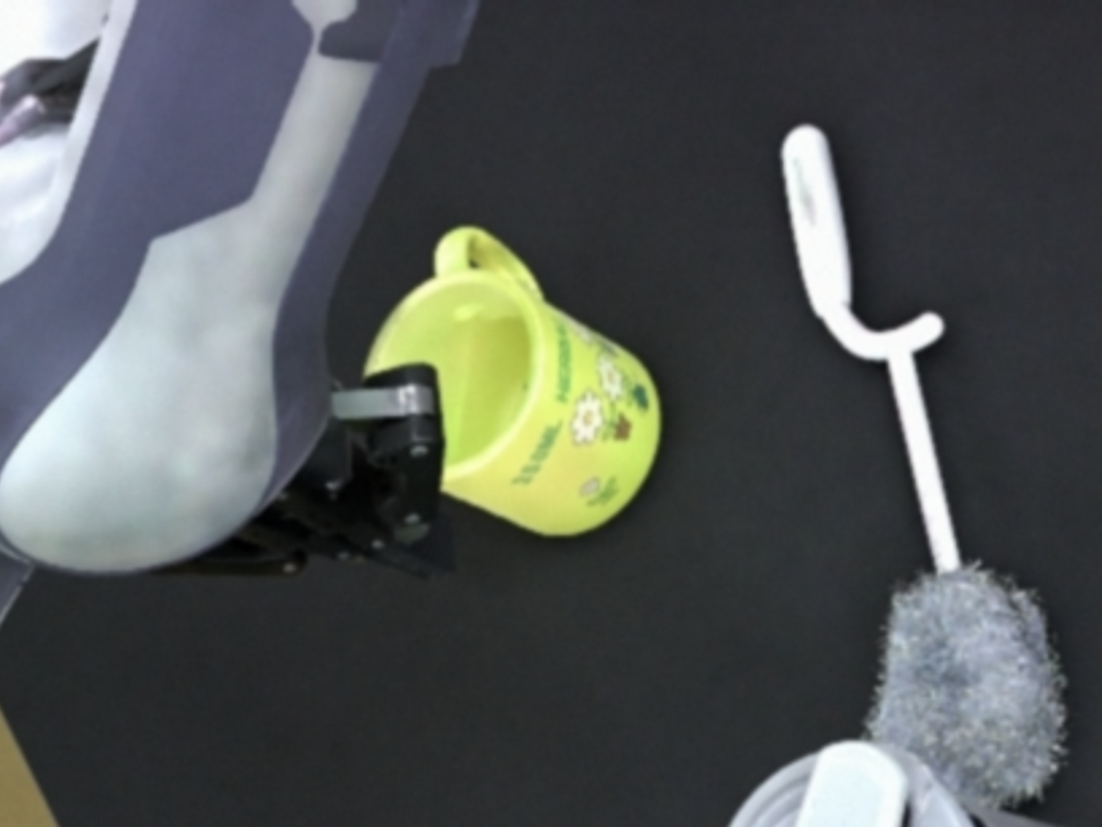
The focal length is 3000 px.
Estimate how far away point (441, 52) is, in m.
0.598
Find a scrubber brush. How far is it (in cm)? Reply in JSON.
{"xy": [995, 687], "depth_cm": 106.8}
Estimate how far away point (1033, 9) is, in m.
1.178
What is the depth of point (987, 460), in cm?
114.6
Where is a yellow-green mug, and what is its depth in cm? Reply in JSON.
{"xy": [609, 420], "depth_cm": 120.2}
